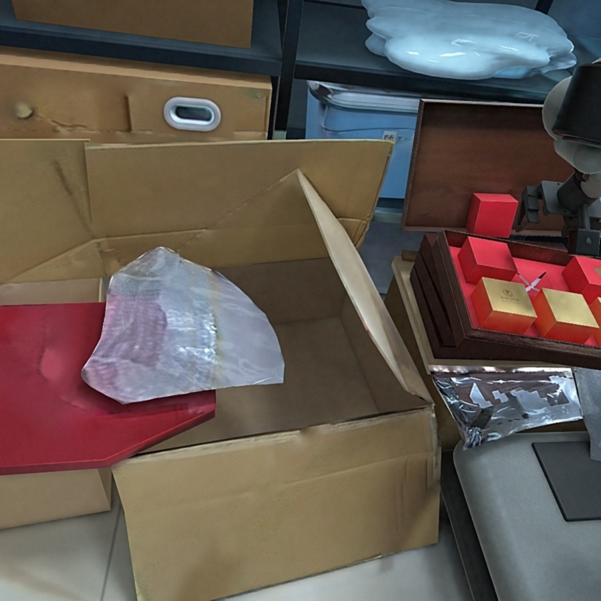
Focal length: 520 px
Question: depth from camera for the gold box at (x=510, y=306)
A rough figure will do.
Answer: 34 inches

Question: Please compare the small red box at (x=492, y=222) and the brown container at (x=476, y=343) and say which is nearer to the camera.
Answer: the brown container

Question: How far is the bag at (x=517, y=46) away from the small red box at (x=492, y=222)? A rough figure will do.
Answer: 13 inches

